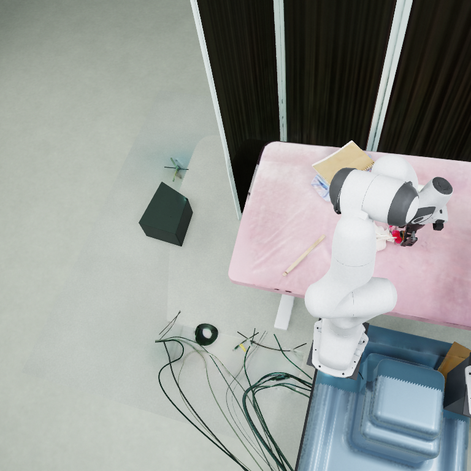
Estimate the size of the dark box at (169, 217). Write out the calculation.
Actual size ~ 29.9 cm
Edges: (157, 239), (182, 195)
Apparent size = sqrt((182 - 157)**2 + (239 - 195)**2) = 51 px
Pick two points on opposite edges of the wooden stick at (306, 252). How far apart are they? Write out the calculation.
Actual size ~ 23.7 cm
Edges: (283, 275), (325, 234)
Apparent size = sqrt((325 - 283)**2 + (275 - 234)**2) = 59 px
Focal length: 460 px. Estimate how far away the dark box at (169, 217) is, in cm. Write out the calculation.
Depth = focal length * actual size / apparent size = 460 * 29.9 / 51 = 269.7 cm
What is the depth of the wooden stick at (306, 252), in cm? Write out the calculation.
Depth = focal length * actual size / apparent size = 460 * 23.7 / 59 = 184.8 cm
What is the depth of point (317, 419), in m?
1.783
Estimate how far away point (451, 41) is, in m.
1.864
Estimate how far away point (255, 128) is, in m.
2.419
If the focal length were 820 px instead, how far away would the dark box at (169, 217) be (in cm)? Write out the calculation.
Depth = focal length * actual size / apparent size = 820 * 29.9 / 51 = 480.7 cm
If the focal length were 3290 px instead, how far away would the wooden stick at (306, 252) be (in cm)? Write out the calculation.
Depth = focal length * actual size / apparent size = 3290 * 23.7 / 59 = 1321.6 cm
